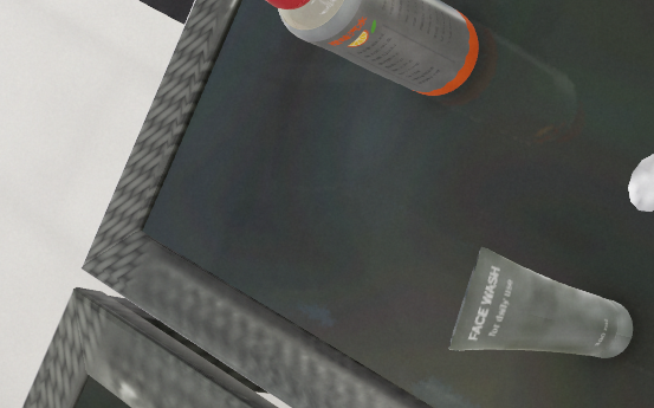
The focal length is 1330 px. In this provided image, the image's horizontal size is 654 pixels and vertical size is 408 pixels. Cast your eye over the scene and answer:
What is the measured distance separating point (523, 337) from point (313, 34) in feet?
0.689

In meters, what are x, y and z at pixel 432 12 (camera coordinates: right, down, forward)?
(0.064, -0.116, 0.803)

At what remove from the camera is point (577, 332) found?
0.706 meters

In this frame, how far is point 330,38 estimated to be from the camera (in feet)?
2.469

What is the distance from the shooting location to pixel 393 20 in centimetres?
77.0

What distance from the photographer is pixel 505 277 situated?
2.157ft

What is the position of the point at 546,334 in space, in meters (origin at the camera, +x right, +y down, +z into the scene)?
(0.114, 0.068, 0.688)

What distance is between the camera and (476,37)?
0.846 metres

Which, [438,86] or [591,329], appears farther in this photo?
[438,86]

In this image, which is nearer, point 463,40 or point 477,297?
point 477,297

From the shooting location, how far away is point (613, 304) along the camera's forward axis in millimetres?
747

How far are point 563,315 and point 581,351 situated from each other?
43 millimetres

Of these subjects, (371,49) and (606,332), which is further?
(371,49)

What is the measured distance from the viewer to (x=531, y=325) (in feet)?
2.220

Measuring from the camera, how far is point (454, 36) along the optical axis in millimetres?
822

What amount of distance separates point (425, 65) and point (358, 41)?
64 millimetres

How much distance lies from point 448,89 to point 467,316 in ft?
0.788
